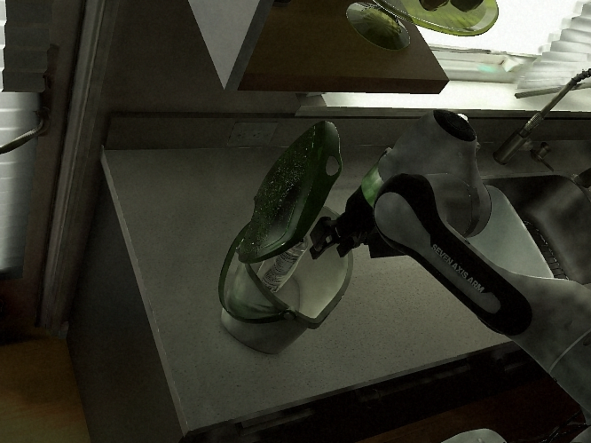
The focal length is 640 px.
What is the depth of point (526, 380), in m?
2.531
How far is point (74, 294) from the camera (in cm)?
183.9
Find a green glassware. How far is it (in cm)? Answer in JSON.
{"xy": [384, 26], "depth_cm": 105.0}
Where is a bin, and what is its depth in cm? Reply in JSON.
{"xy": [314, 288], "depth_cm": 130.8}
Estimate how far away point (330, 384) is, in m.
1.281
